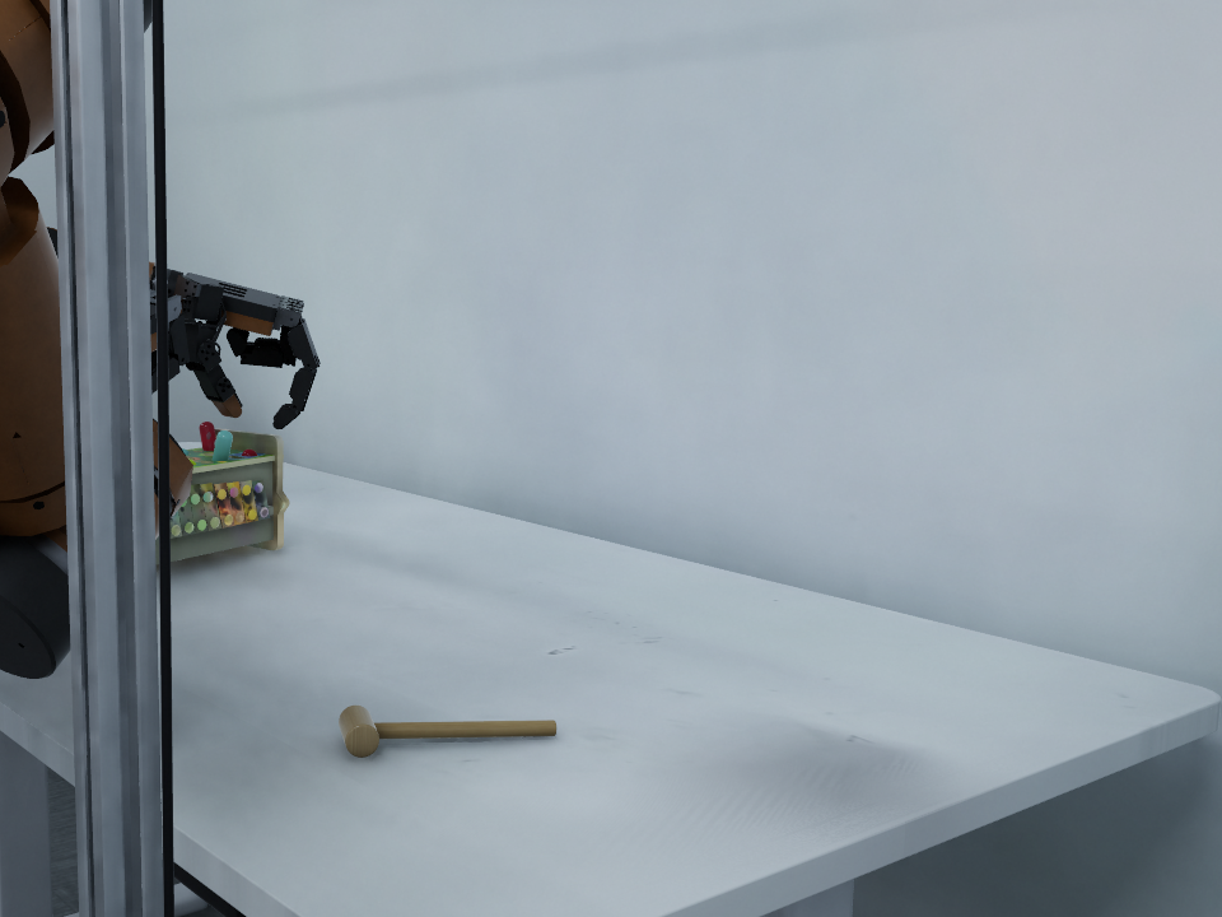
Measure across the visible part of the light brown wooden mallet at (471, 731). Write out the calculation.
Real size ≈ 16.1 cm
Edges: (341, 731), (555, 731)
Apparent size = 555 - 341 = 214 px
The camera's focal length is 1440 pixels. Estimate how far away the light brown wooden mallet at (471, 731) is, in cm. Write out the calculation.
Distance from the camera = focal length * real size / apparent size = 1440 * 16.1 / 214 = 108.3 cm
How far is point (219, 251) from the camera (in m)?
2.569
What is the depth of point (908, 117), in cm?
142.4
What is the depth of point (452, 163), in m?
2.012
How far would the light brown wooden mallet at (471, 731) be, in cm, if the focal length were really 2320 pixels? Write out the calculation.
Distance from the camera = focal length * real size / apparent size = 2320 * 16.1 / 214 = 174.5 cm
